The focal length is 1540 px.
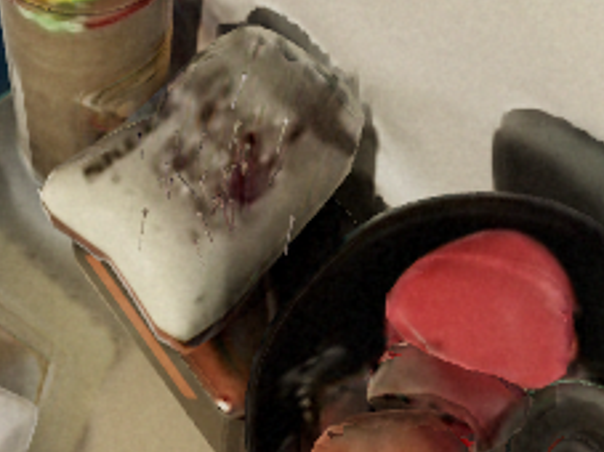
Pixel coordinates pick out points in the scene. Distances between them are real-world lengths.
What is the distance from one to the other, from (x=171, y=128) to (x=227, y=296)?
0.054 metres

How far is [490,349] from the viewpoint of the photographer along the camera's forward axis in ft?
1.280

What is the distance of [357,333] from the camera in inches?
15.82

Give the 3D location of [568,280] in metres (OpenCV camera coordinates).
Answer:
(0.067, 0.014, 0.391)

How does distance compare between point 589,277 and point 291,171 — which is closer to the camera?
point 589,277

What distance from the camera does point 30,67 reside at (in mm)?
518

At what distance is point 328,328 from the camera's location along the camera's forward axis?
15.67 inches

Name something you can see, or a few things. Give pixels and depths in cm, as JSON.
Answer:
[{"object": "white pin cushion", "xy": [179, 166], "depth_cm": 46.4}, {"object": "black box", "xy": [139, 336], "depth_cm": 52.6}]

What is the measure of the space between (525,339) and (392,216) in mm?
46

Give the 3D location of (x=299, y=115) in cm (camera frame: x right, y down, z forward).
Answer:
(-0.1, -3.4, 47.5)

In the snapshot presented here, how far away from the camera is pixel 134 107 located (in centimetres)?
54.7

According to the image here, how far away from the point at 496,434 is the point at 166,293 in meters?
0.124

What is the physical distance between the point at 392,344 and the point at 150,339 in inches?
5.38

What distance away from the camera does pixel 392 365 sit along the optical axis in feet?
1.296

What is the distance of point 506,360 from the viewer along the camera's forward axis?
1.279 ft

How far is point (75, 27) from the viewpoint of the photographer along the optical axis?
1.579 feet
